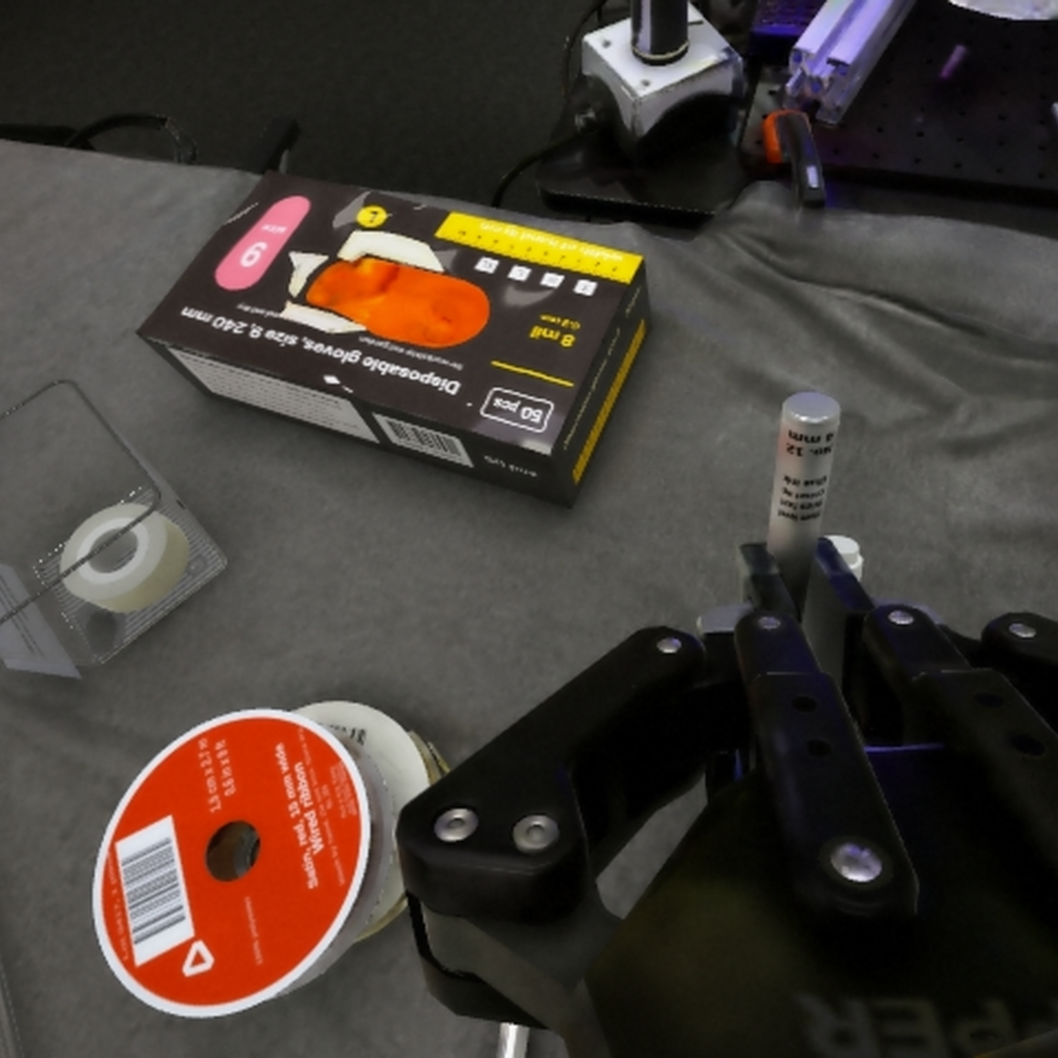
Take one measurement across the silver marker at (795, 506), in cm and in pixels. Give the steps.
True span ~ 1.1 cm
Edges: (771, 503), (824, 511)
Span in the image = sqrt((824 - 771)**2 + (511 - 503)**2) = 54 px
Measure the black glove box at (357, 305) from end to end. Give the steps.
True span ~ 25.0 cm
Edges: (196, 256), (625, 388)
Span in the image = sqrt((625 - 196)**2 + (388 - 256)**2) = 449 px
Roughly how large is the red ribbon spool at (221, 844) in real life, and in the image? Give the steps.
True span ~ 10.2 cm
Edges: (145, 768), (336, 959)
Span in the image = sqrt((336 - 145)**2 + (959 - 768)**2) = 270 px
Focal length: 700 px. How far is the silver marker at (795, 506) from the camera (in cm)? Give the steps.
Depth = focal length * true span / span in the image = 700 * 1.1 / 54 = 14.3 cm
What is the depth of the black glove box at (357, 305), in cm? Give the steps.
Depth = focal length * true span / span in the image = 700 * 25.0 / 449 = 39.0 cm
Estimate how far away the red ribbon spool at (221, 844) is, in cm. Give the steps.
Depth = focal length * true span / span in the image = 700 * 10.2 / 270 = 26.4 cm
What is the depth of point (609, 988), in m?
0.07
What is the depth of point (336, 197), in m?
0.41
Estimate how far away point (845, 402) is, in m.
0.39
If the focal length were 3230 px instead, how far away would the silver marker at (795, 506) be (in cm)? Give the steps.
Depth = focal length * true span / span in the image = 3230 * 1.1 / 54 = 65.8 cm
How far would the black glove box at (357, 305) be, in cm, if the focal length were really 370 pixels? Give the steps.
Depth = focal length * true span / span in the image = 370 * 25.0 / 449 = 20.6 cm
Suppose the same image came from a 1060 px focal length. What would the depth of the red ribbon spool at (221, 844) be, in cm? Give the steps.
Depth = focal length * true span / span in the image = 1060 * 10.2 / 270 = 40.0 cm
